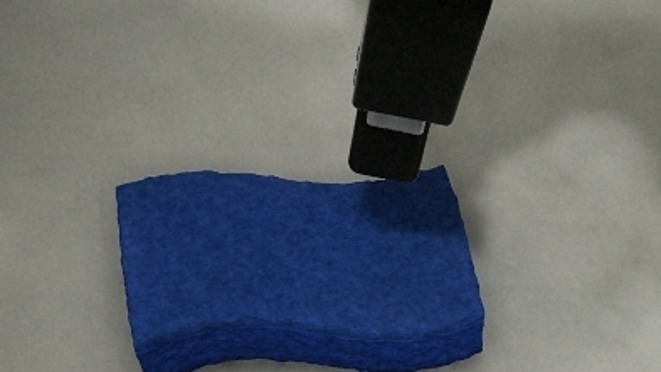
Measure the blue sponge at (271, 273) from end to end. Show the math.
Actual span ≈ 11.0 cm
Edge pixels: (124, 280), (472, 264)
Span in pixels = √((472 − 124)² + (280 − 264)²) = 348 px
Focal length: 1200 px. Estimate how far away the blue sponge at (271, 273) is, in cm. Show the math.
Distance = focal length × actual span ÷ span in pixels = 1200 × 11.0 ÷ 348 = 37.9 cm
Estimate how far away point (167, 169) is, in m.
0.435
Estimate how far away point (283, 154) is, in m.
0.449
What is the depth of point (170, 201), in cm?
39.3
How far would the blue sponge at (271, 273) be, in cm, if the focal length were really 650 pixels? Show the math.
Distance = focal length × actual span ÷ span in pixels = 650 × 11.0 ÷ 348 = 20.5 cm
